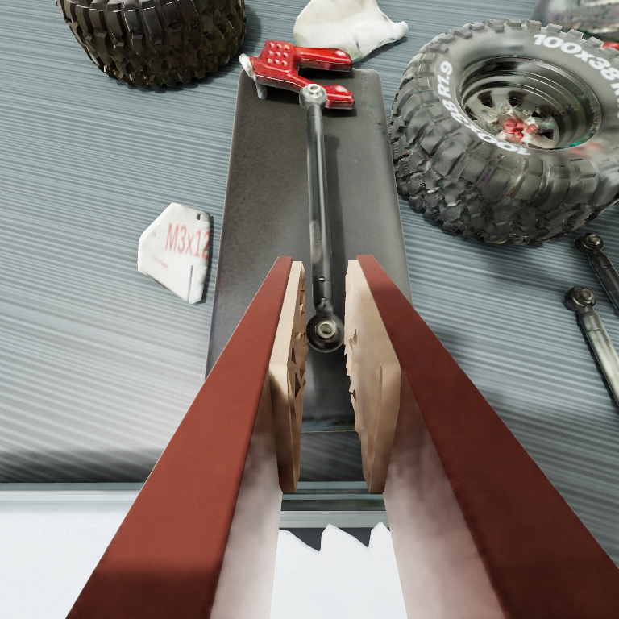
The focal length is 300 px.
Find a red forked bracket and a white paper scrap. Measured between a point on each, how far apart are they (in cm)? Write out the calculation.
Red forked bracket: pixel (281, 75), depth ≈ 13.0 cm
White paper scrap: pixel (182, 235), depth ≈ 13.4 cm
Offset across the image ≈ 8.2 cm
Depth offset = 13.4 - 13.0 = 0.4 cm
Distance = √(offset across the image² + depth offset²) = √(8.2² + 0.4²) = 8.2 cm
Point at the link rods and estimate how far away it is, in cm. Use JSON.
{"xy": [321, 281], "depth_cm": 7.6}
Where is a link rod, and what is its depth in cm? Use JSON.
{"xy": [610, 367], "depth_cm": 10.5}
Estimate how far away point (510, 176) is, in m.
0.098
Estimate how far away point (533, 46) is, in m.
0.124
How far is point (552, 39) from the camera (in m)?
0.123
